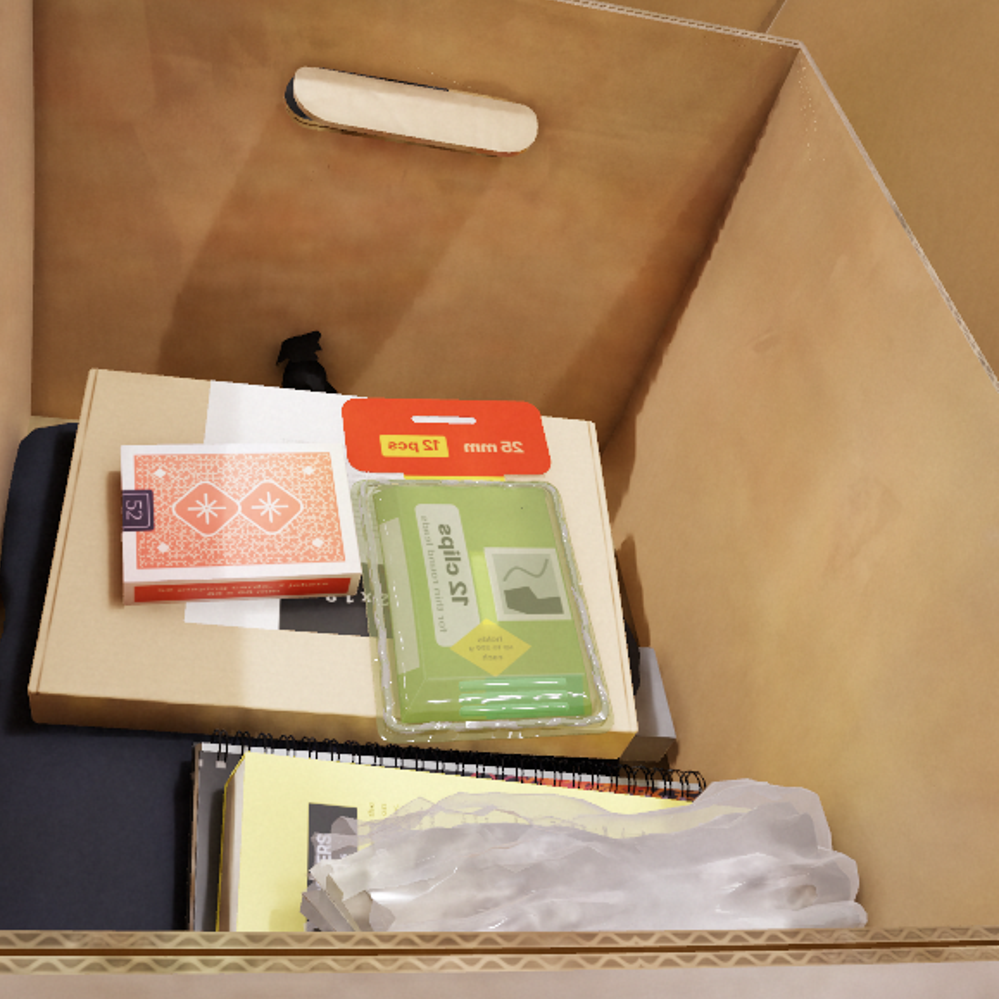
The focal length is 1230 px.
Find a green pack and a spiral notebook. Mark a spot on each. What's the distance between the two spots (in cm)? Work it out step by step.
Green pack: at (452, 635), depth ~ 48.2 cm
Spiral notebook: at (209, 768), depth ~ 44.2 cm
Difference across the image ~ 9.7 cm
Depth difference = 48.2 - 44.2 = 4.0 cm
Total distance = sqrt(difference across the image**2 + depth difference**2) = sqrt(9.7**2 + 4.0**2) = 10.5 cm
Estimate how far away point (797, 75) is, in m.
0.51
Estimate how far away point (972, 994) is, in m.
0.25
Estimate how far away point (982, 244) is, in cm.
45.4
